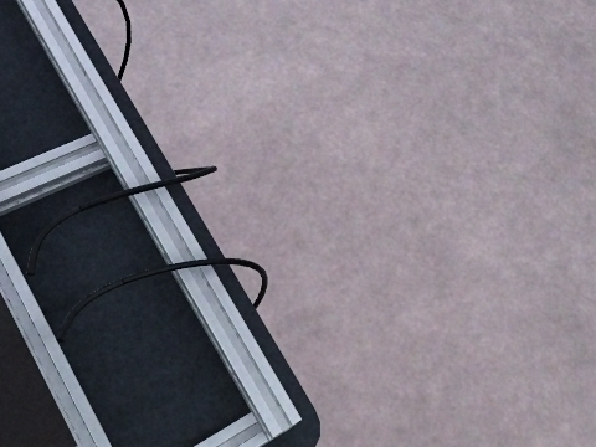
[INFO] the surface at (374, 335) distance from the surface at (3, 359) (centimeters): 85.4
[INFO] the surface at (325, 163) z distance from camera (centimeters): 131.7
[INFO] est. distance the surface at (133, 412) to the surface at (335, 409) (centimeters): 73.6
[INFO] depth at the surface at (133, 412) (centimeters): 45.9
